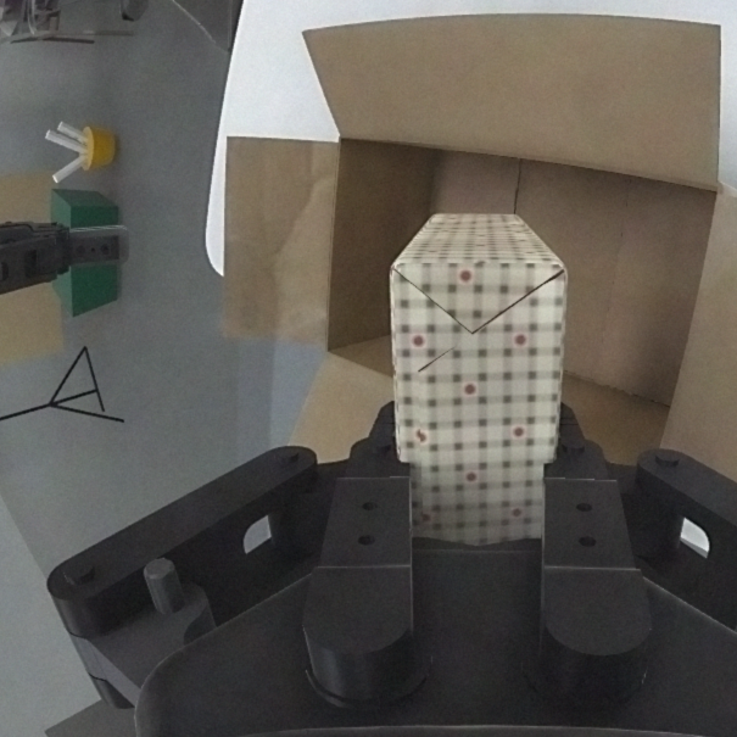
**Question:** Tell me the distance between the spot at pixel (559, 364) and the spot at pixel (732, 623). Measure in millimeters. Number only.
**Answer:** 56

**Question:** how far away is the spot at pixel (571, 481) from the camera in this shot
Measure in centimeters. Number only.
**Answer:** 8.8

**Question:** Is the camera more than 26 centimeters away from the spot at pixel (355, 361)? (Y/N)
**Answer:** Y

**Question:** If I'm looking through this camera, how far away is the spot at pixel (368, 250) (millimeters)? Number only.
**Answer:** 382

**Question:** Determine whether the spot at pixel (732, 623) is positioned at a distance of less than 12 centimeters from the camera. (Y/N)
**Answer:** Y

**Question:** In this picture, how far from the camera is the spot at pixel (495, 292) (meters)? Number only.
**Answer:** 0.096

